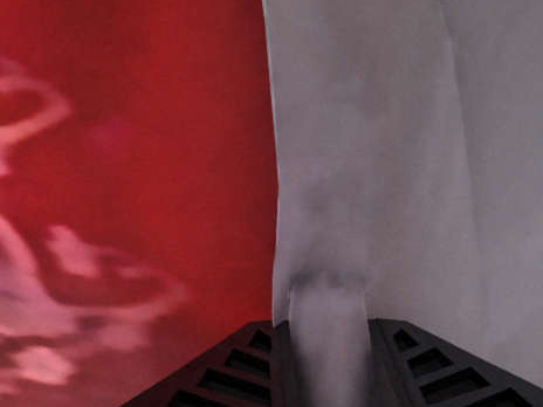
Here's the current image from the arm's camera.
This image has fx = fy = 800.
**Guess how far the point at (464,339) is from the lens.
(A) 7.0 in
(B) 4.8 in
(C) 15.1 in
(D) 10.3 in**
B

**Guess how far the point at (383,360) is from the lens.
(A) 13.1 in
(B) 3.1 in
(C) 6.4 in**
B

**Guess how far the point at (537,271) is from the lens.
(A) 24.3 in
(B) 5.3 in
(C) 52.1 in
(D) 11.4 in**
B

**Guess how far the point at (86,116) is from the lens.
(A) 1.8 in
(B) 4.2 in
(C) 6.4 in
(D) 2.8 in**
C

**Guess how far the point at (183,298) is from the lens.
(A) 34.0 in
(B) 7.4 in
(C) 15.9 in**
B

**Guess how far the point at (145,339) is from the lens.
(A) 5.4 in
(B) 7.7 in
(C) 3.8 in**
B

